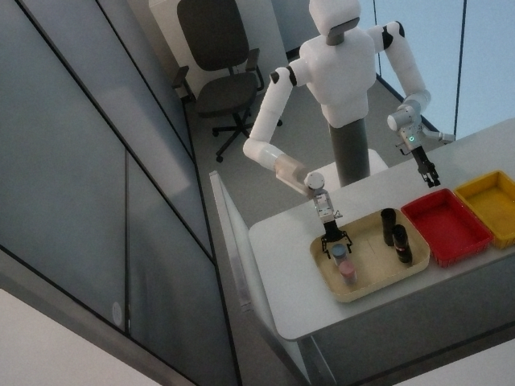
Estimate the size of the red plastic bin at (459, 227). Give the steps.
Real size ≈ 24.6 cm
Edge pixels: (427, 194), (469, 256)
Size in the image = √((469 - 427)² + (256 - 194)²) = 75 px
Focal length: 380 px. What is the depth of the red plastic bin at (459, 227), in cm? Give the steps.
Distance = focal length × real size / size in the image = 380 × 24.6 / 75 = 124.6 cm
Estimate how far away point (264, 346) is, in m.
2.01
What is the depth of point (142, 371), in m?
1.06
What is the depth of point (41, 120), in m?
1.09
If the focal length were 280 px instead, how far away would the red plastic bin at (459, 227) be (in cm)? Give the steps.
Distance = focal length × real size / size in the image = 280 × 24.6 / 75 = 91.8 cm
